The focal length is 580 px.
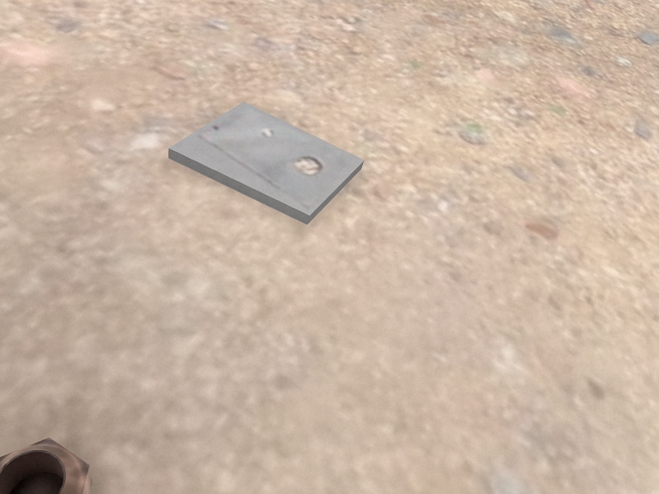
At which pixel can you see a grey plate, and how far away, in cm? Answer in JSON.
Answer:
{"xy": [256, 159], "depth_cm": 21.2}

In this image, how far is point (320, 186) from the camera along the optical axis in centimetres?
21.0

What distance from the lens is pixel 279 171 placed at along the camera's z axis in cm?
21.0

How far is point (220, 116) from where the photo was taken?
223 mm

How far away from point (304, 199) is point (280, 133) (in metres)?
0.036

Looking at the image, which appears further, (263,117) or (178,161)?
(263,117)

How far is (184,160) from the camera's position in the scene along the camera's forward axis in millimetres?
206

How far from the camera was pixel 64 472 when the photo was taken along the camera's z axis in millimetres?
120

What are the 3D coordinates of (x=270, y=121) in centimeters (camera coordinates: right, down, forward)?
(-2.3, -4.9, 22.8)

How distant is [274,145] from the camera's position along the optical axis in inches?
8.62

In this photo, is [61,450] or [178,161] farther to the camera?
[178,161]

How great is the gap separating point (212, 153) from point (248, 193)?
2.0cm

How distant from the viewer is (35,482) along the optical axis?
0.128m

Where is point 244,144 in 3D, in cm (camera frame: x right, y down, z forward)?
(-3.1, -3.8, 21.5)

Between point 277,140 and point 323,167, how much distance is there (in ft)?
0.069

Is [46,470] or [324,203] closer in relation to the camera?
[46,470]

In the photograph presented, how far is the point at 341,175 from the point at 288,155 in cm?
2.1

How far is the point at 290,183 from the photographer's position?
207 mm
